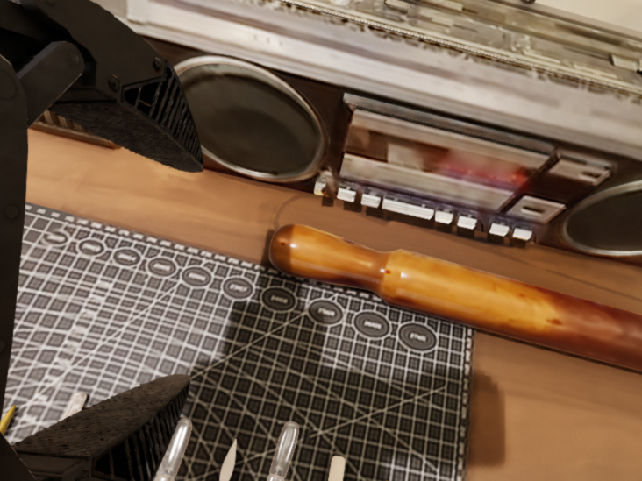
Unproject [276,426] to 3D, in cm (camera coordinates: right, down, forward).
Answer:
(-2.6, 11.8, 24.6)

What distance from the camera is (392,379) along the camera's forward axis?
10.36 inches

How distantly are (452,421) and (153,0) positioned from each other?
308 mm

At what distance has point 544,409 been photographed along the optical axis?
0.27m

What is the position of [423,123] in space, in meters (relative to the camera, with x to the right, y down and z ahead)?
(0.063, -0.071, 0.226)

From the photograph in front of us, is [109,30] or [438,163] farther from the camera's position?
[438,163]

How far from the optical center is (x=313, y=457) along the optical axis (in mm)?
240

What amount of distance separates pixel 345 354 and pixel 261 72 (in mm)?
188

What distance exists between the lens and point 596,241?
11.70 inches

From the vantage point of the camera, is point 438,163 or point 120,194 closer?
point 438,163

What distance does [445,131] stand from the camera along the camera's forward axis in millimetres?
226

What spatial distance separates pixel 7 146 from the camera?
0.07 meters

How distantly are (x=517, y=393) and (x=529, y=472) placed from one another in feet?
0.16

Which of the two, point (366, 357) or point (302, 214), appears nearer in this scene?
point (366, 357)

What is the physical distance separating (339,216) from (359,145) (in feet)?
0.26

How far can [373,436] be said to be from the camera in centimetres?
24.7

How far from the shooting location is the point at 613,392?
27.4 cm

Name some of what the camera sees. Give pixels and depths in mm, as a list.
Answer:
- grey boombox radio [401,131]: 234 mm
- wooden rolling pin [332,256]: 262 mm
